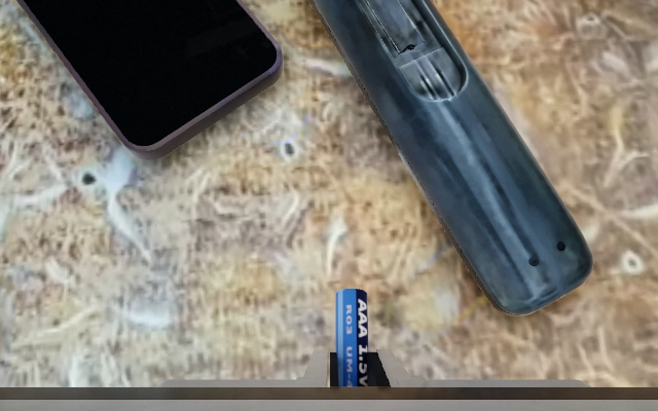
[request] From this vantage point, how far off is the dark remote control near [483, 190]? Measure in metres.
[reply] 0.201 meters.
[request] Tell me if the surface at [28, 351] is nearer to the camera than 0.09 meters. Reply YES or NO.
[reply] NO.
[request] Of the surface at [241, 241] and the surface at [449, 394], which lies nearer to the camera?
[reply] The surface at [449, 394].
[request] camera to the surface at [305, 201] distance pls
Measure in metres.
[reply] 0.223 meters.
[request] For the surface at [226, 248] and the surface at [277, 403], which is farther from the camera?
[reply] The surface at [226, 248].
